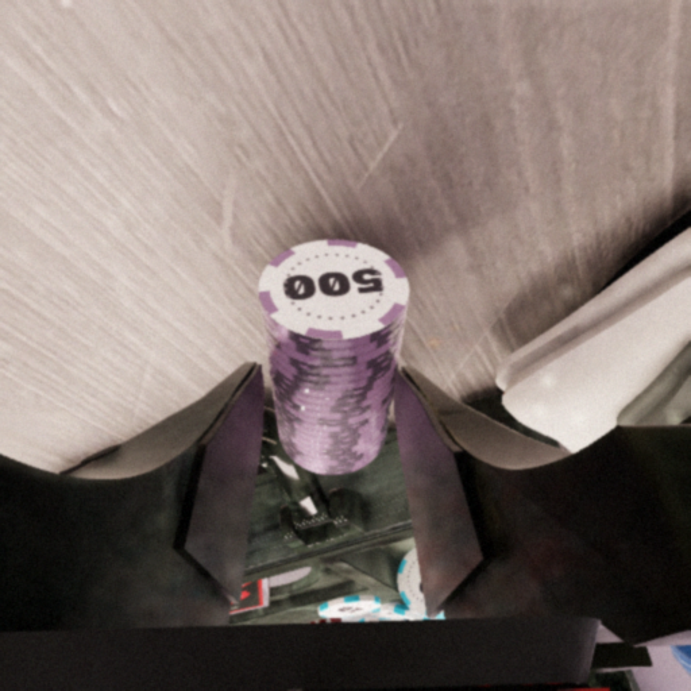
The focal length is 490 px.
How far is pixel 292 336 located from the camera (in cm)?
11.5

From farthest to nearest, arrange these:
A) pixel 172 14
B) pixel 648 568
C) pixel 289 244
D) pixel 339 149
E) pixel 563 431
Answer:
pixel 563 431, pixel 289 244, pixel 339 149, pixel 172 14, pixel 648 568

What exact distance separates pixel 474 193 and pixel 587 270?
63 mm

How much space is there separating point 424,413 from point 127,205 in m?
0.102

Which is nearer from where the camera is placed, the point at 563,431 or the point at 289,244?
the point at 289,244

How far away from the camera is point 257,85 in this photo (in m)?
0.118

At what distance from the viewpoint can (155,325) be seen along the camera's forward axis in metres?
0.174

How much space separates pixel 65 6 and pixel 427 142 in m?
0.089

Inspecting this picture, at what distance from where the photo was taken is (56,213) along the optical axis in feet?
0.448

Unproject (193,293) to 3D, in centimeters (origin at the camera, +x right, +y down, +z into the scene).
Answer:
(-5.2, -1.8, 16.5)

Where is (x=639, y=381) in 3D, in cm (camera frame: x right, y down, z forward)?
(9.7, 1.2, 16.0)

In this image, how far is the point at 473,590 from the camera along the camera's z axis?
0.279 ft

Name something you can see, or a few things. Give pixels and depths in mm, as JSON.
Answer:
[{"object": "purple poker chip roll", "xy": [340, 347], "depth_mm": 114}, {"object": "white poker chip", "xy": [335, 612], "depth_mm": 300}]

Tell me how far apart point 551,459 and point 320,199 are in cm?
10.3

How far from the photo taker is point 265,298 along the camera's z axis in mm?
121

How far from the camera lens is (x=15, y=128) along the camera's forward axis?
11.8cm

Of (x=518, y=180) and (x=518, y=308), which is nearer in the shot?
(x=518, y=180)

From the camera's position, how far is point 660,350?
5.85 inches
